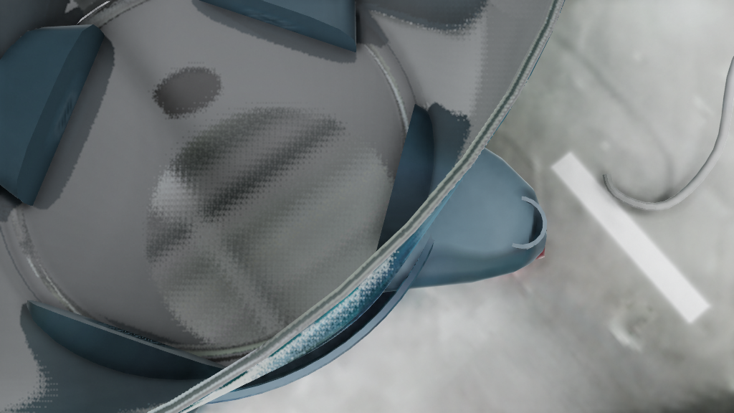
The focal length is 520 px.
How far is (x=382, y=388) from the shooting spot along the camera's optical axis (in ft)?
1.218

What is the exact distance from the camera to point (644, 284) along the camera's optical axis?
39.2 cm

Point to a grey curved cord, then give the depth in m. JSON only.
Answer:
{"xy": [730, 76], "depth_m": 0.365}

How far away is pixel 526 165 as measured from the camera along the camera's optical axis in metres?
0.413

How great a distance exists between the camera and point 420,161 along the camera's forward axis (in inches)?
12.38

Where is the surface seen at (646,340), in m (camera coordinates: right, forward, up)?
(0.207, 0.382, -0.100)

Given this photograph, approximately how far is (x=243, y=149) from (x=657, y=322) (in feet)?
1.074

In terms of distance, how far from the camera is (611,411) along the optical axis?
1.213 feet

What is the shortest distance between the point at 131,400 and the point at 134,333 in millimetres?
123

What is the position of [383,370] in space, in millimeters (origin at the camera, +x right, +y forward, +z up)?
(12, 374, -119)

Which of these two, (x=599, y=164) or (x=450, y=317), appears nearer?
(x=450, y=317)

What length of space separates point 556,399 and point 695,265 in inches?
5.95

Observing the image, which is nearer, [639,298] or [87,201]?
[87,201]

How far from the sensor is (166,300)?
0.319m

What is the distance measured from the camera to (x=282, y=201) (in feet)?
1.099

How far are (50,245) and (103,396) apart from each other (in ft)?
0.510

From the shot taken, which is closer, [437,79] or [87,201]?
[437,79]

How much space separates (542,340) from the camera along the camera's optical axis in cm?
38.1
